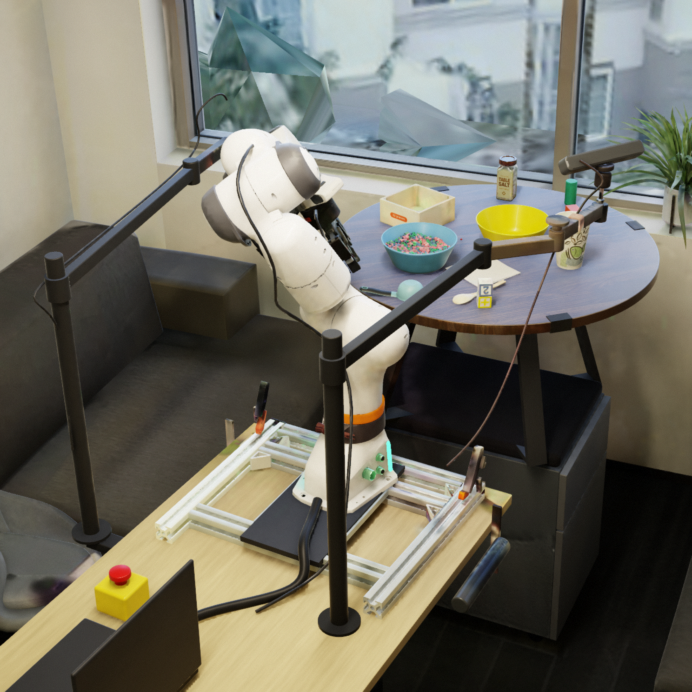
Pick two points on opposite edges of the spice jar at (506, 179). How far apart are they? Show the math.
Physical span ≈ 9.1 cm
Edges: (506, 200), (507, 166)
Span in pixels = √((507 - 506)² + (200 - 166)²) = 34 px
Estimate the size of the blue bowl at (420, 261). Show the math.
Physical span ≈ 15.5 cm
Edges: (384, 248), (453, 248)
Span in pixels = 453 - 384 = 69 px
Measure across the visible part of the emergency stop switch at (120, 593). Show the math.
Physical span ≈ 9.0 cm
Edges: (103, 613), (138, 574)
Span in pixels = √((138 - 103)² + (613 - 574)²) = 52 px
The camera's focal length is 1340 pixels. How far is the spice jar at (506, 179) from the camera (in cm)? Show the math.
Distance = focal length × physical span / span in pixels = 1340 × 9.1 / 34 = 358.6 cm
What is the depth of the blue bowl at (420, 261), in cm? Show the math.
Distance = focal length × physical span / span in pixels = 1340 × 15.5 / 69 = 301.0 cm
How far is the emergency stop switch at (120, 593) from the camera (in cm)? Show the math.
Distance = focal length × physical span / span in pixels = 1340 × 9.0 / 52 = 231.9 cm
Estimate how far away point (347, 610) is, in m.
2.329
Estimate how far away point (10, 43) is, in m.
4.005
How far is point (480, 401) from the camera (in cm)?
334.1
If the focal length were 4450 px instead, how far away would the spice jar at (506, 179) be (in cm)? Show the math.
Distance = focal length × physical span / span in pixels = 4450 × 9.1 / 34 = 1191.0 cm
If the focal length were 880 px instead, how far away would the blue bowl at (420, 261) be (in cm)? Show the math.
Distance = focal length × physical span / span in pixels = 880 × 15.5 / 69 = 197.7 cm
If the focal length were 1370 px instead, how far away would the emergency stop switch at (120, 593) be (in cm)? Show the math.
Distance = focal length × physical span / span in pixels = 1370 × 9.0 / 52 = 237.1 cm
